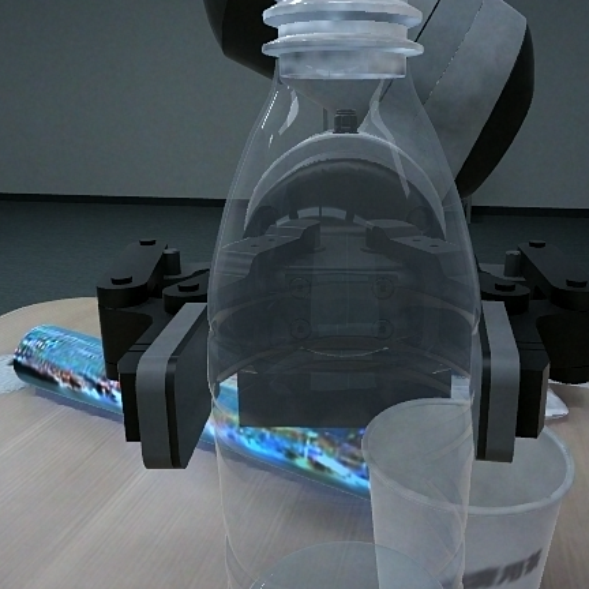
Where does pixel (x=535, y=251) sit, left or right, with respect to the gripper? Return JSON. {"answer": "right"}
Looking at the image, is pixel (x=2, y=432) situated on the gripper's left or right? Return JSON. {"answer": "left"}
Advance the TCP 8.2cm along its approach direction: would it remain short of pixel (x=535, y=251)? Return JSON. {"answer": true}
